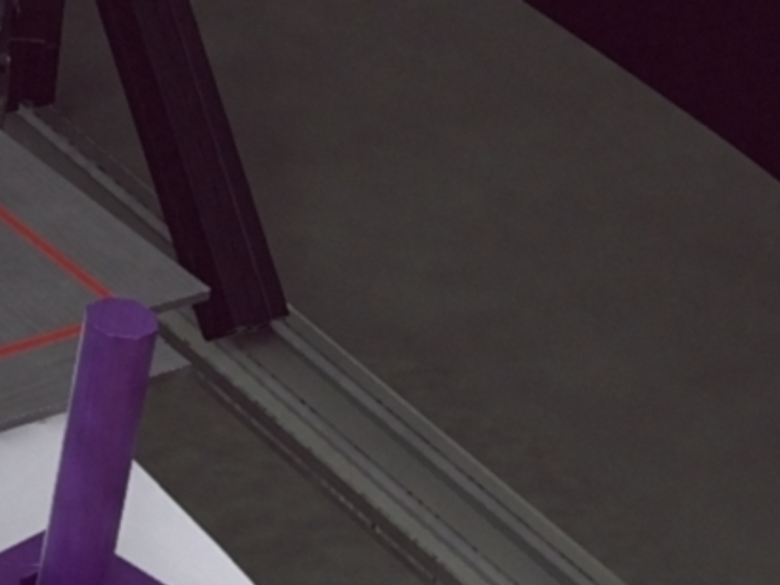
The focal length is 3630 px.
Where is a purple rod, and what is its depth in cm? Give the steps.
Location: (85, 580)
Edge pixels: (59, 452), (132, 466)
Size in pixels = √((132 - 59)² + (466 - 452)²) = 74 px
Physical size ≈ 1.5 cm
Depth = focal length · physical size / size in pixels = 3630 · 1.5 / 74 = 73.6 cm
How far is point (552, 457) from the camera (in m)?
2.011
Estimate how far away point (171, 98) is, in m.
2.004
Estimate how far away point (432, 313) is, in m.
2.123
